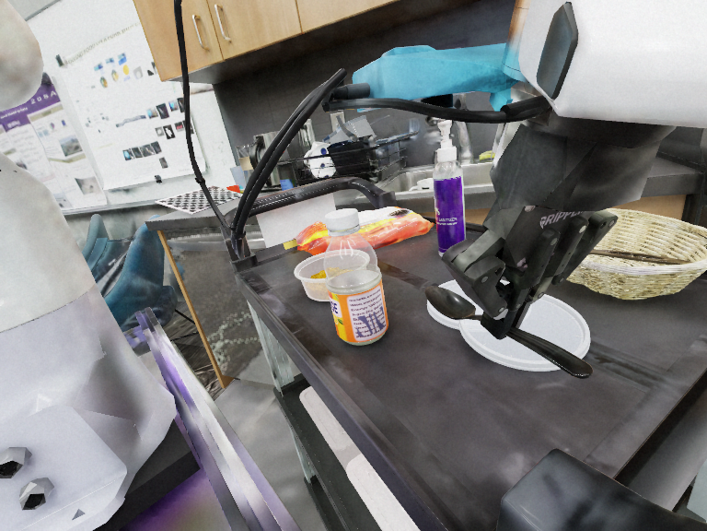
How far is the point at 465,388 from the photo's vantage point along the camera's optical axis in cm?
28.7

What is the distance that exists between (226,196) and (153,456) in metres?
1.31

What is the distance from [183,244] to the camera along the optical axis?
117.1 cm

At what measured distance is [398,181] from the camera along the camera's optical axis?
123.0 cm

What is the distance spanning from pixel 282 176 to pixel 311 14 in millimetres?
554

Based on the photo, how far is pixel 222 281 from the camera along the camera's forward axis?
1240 millimetres

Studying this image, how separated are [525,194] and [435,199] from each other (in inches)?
14.45

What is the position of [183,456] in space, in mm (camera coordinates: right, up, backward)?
(-138, -155, -266)

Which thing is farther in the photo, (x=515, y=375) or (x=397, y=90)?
(x=515, y=375)

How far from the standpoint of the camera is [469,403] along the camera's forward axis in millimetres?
271

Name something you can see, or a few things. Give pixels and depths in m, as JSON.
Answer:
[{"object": "black dish rack", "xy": [374, 179], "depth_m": 1.144}, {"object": "clear bottle", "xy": [365, 298], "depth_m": 0.342}, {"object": "black container", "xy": [335, 148], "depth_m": 1.153}, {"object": "purple pump bottle", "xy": [453, 179], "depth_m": 0.493}, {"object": "fork", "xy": [607, 253], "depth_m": 0.403}]

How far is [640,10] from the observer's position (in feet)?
0.28

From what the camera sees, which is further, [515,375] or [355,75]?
[515,375]

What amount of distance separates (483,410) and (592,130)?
0.702ft

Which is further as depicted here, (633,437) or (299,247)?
(299,247)

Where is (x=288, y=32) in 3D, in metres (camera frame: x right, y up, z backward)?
(-0.215, 0.772, -1.089)

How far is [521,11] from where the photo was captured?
135 mm

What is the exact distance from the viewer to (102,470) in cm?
24.3
